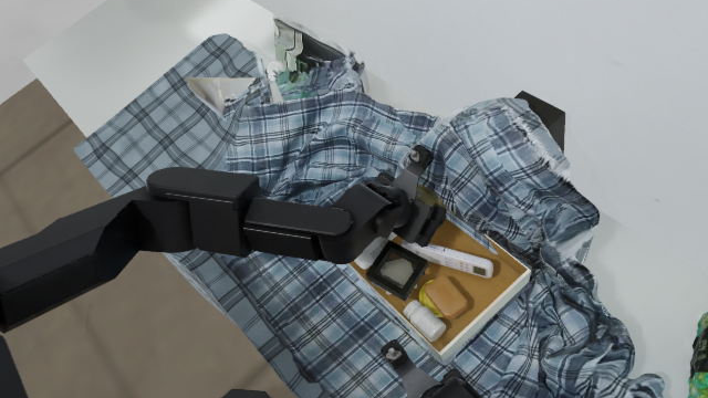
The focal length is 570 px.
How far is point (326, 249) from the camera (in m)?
0.775
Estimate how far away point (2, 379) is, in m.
0.452
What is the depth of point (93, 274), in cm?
73.3
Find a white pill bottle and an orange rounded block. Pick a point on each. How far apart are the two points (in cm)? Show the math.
White pill bottle: at (430, 330), depth: about 83.3 cm
Orange rounded block: at (439, 291), depth: about 86.6 cm
Offset across the image: about 5.4 cm
Depth offset = 86.6 - 83.3 = 3.3 cm
Straight-line distance = sqrt(offset across the image^2 + depth offset^2) = sqrt(5.4^2 + 3.3^2) = 6.3 cm
